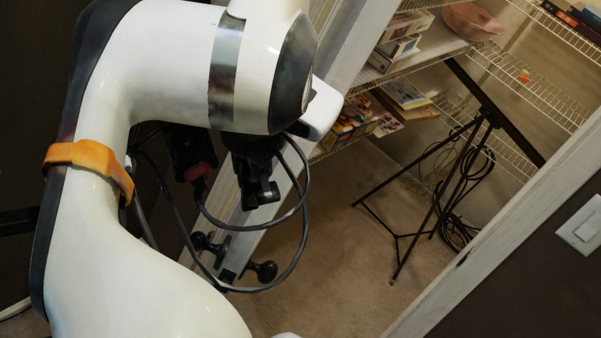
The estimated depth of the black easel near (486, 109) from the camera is 2.15m.
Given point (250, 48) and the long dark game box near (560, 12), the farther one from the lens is the long dark game box near (560, 12).
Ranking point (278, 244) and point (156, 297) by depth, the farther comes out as point (278, 244).
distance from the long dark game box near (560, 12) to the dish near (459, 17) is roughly 0.39m
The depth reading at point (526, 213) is 1.11m.
